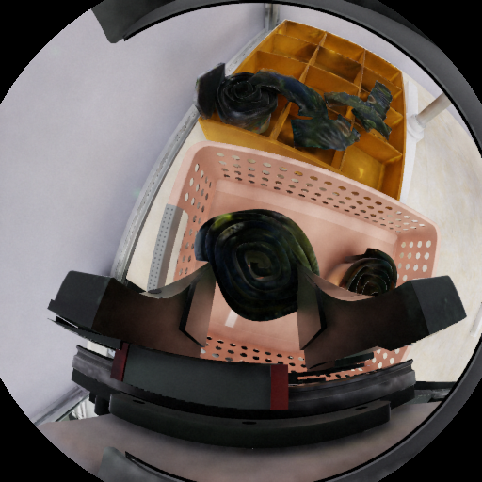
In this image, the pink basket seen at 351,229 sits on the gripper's right.
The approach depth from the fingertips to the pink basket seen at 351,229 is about 8.0 cm.
